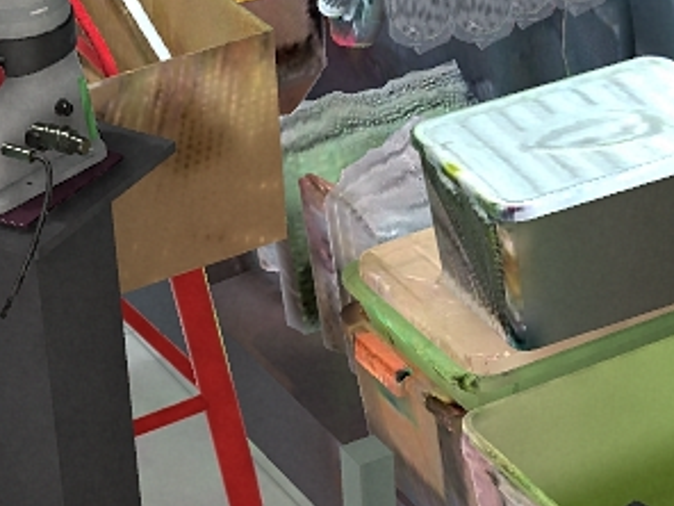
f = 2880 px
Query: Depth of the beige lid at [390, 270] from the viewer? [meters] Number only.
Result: 3.29
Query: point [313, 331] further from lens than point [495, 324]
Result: yes
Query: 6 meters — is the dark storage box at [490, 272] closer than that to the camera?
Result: yes
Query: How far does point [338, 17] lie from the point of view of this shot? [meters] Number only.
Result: 3.37
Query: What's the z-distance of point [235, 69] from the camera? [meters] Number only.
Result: 3.20
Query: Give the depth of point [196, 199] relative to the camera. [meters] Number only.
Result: 3.25
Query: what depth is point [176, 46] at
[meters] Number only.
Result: 3.45
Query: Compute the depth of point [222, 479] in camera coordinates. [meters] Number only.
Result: 3.62
